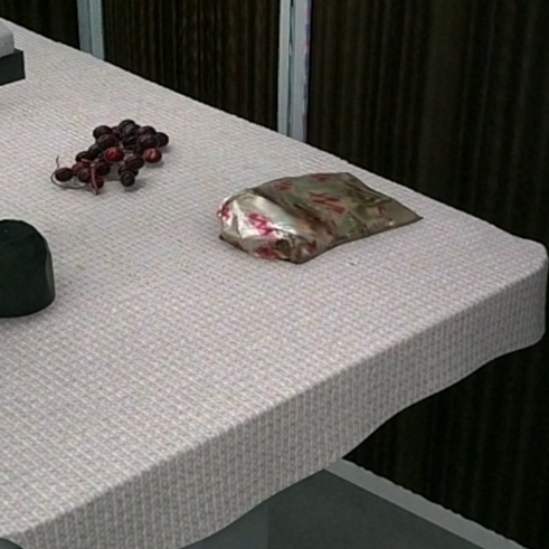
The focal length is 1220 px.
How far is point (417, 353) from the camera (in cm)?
106.4
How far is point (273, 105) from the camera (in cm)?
172.2
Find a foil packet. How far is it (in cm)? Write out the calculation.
Pixel: (297, 211)
Opposite edges: (223, 241), (381, 193)
Size in pixels = √((381 − 223)² + (241 − 193)²) = 165 px
Physical size ≈ 17.2 cm
Distance from the camera = focal length × physical size ÷ size in pixels = 1220 × 17.2 ÷ 165 = 127.2 cm
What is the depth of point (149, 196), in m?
1.268
